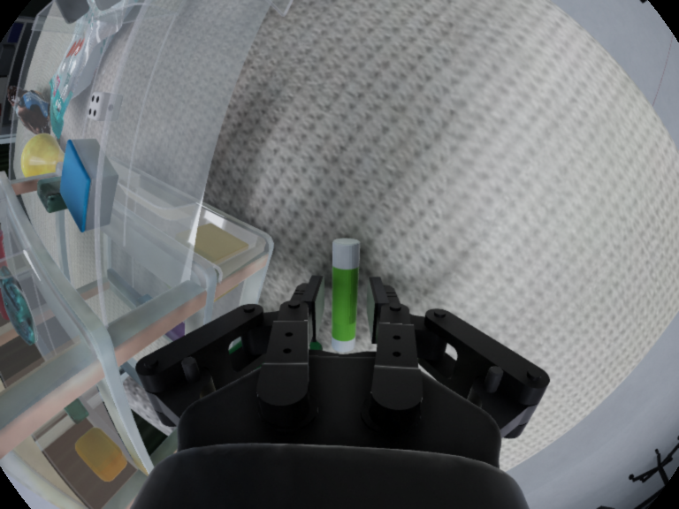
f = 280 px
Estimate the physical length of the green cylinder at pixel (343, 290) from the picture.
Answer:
5 cm
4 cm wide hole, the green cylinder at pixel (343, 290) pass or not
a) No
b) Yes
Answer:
b
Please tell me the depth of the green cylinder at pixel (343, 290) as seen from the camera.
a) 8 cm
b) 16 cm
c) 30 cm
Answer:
b
